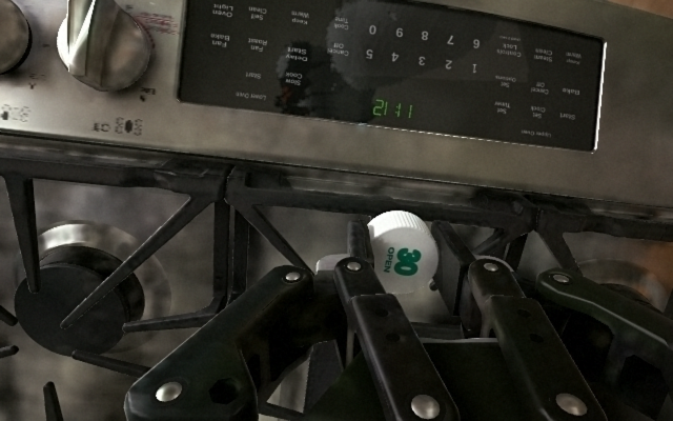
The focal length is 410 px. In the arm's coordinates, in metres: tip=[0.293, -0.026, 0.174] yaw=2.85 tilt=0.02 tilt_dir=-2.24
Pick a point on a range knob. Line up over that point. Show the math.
Range knob: pixel (106, 52)
Where the gripper would land: (366, 172)
Gap right in the image ≈ -0.162 m
Gap up in the image ≈ 0.073 m
Image right, in the arm's axes = (cos(yaw), sin(yaw)) = (cos(2.85), sin(2.85)) = (-0.958, 0.287)
Image up, in the arm's axes = (-sin(yaw), cos(yaw)) = (-0.287, -0.958)
Move = gap right × image right + gap up × image up = -0.162 × (-0.958, 0.287) + 0.073 × (-0.287, -0.958) = (0.134, -0.116) m
Goal = tip + move = (0.293, -0.026) + (0.134, -0.116) = (0.427, -0.142) m
Length of the move = √(0.134² + (-0.116)²) = 0.177 m
Lined up already (within 0.02 m)? 0.177 ≥ 0.02, so no
